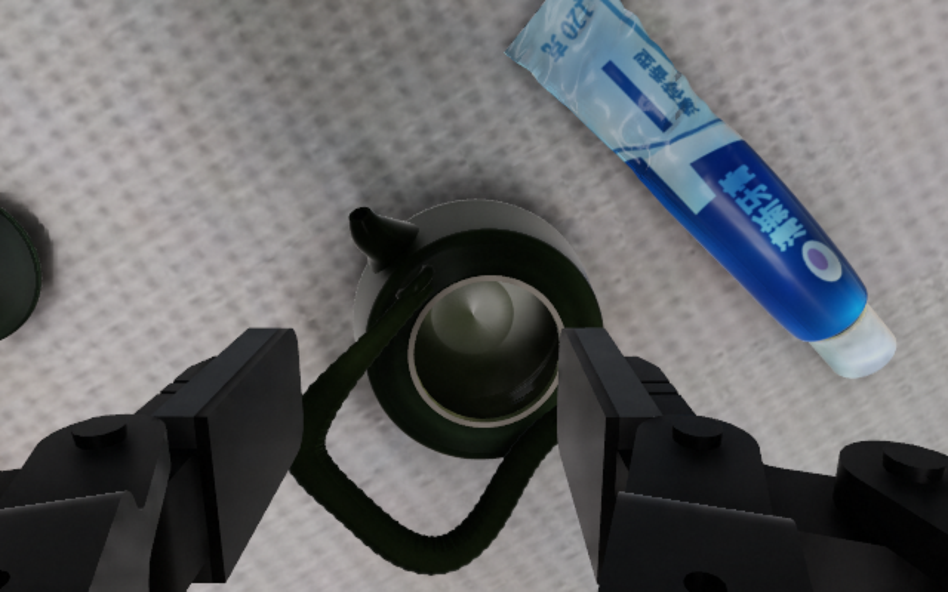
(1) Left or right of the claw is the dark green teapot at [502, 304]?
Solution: right
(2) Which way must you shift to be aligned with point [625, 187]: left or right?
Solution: right
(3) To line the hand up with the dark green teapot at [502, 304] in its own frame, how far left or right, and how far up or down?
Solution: Right: 0.8 inches, down: 1.3 inches
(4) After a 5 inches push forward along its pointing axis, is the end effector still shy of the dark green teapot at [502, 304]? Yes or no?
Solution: Yes
